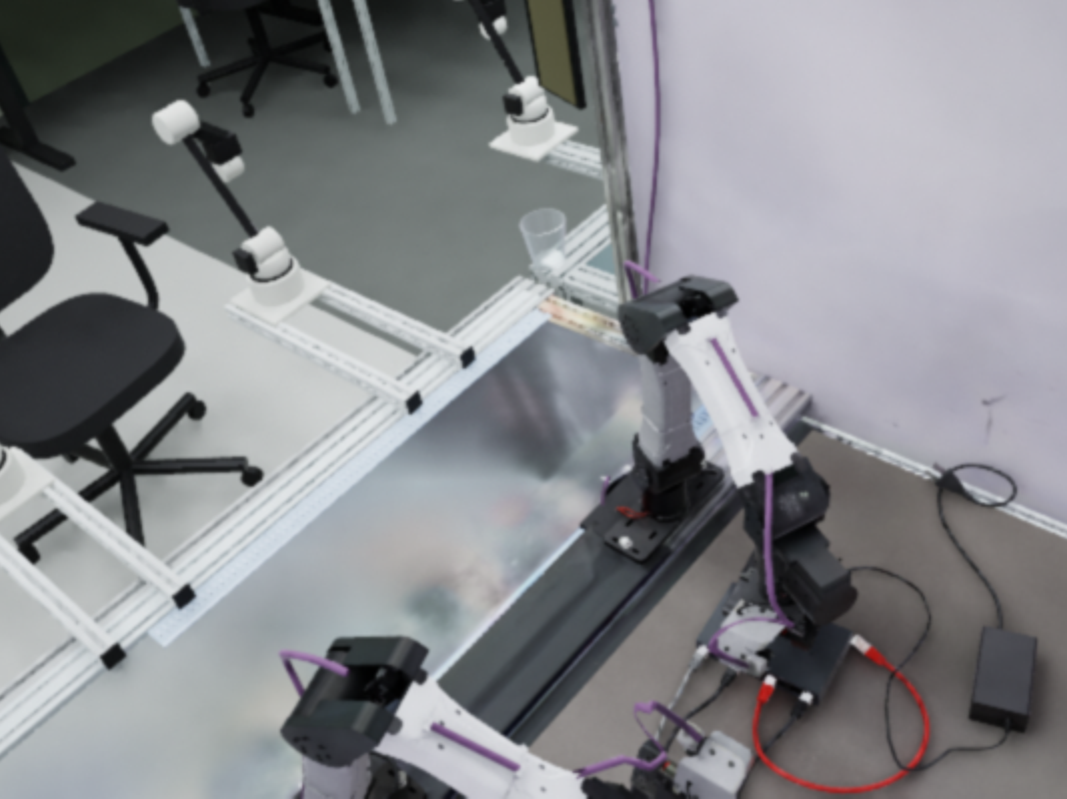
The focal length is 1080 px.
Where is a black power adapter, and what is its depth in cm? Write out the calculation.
Pixel: (993, 669)
Edges: (997, 726), (1011, 632)
Size in pixels = √((1011 - 997)² + (726 - 632)²) = 95 px
Actual size ≈ 11.0 cm
Depth = focal length · actual size / size in pixels = 1080 · 11.0 / 95 = 125.1 cm
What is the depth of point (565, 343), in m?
1.833
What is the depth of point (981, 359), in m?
1.379
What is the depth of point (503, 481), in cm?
161.8
